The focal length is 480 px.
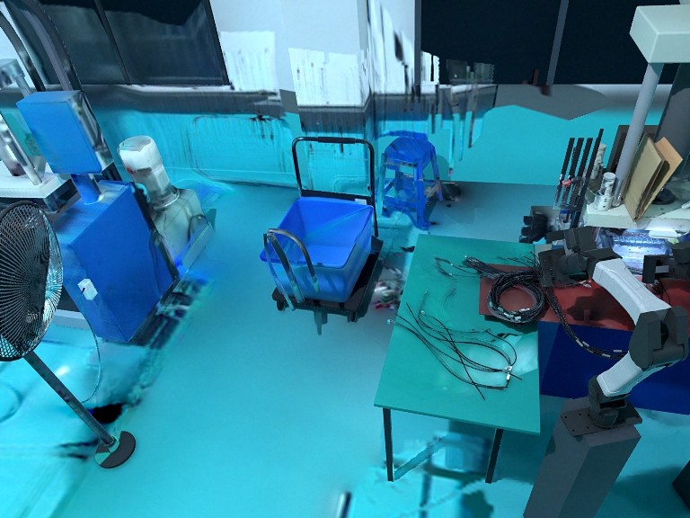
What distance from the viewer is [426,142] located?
322.4cm

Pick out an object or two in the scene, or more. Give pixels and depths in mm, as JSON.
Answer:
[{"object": "black hand cart", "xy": [346, 140], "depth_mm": 2680}, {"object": "blue plastic stool", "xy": [416, 158], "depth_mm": 3082}]

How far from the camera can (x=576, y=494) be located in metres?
1.444

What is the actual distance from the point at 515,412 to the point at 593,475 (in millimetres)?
268

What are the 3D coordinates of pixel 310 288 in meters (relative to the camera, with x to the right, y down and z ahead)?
(-0.188, 0.159, 2.618)

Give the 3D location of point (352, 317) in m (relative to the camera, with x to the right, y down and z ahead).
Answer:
(0.042, 0.318, 2.644)

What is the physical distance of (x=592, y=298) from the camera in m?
1.641

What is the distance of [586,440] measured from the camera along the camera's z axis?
1.272 m

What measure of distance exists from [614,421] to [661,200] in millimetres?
868

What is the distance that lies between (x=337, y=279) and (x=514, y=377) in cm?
117.5

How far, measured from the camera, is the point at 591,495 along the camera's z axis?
1472 mm

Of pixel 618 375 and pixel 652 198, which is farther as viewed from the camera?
pixel 652 198

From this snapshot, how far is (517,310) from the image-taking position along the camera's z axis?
1.628 m

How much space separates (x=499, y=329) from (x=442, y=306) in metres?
0.211

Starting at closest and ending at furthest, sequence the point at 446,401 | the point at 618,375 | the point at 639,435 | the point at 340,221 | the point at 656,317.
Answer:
the point at 656,317 → the point at 618,375 → the point at 639,435 → the point at 446,401 → the point at 340,221

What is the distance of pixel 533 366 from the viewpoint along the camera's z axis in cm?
153.3

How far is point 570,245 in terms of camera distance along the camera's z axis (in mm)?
1263

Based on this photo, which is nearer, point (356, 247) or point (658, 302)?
point (658, 302)
